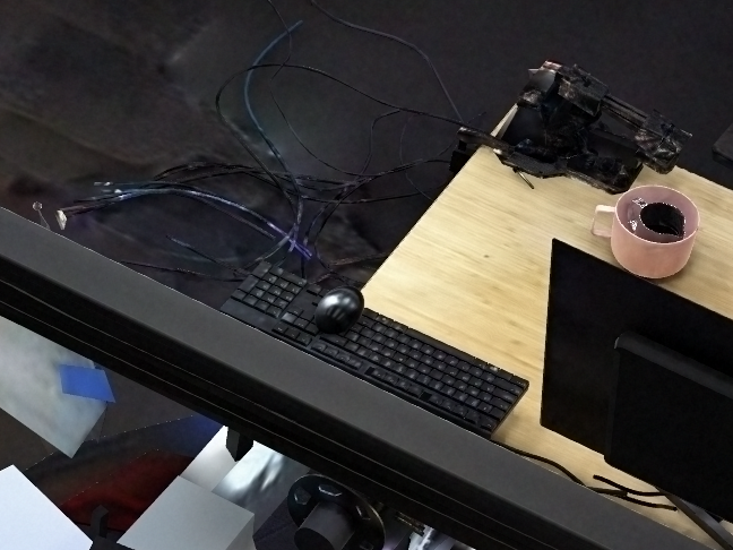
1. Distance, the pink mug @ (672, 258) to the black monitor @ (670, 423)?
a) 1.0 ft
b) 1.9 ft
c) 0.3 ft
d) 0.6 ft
b
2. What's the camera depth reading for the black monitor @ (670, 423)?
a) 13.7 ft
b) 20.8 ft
a
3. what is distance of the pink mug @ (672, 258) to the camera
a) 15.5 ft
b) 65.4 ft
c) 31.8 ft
a
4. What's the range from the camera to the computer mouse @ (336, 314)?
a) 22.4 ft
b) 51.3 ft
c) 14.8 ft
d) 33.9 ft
c
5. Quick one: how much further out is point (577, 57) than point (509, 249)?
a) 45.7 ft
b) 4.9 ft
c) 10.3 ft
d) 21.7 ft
b
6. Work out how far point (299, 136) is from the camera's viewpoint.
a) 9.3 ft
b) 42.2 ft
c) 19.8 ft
c
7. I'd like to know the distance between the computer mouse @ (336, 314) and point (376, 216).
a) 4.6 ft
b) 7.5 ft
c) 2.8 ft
a
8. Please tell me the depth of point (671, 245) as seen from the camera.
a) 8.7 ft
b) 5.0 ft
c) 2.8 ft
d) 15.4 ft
d
